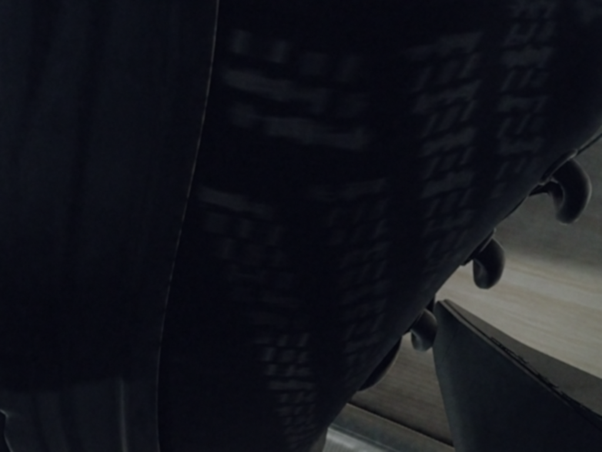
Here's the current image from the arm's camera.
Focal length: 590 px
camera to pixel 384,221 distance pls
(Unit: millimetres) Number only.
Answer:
80
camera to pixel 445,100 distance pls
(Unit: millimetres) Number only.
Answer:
73
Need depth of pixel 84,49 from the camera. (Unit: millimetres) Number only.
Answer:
59
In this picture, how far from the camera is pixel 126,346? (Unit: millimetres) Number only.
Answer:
80
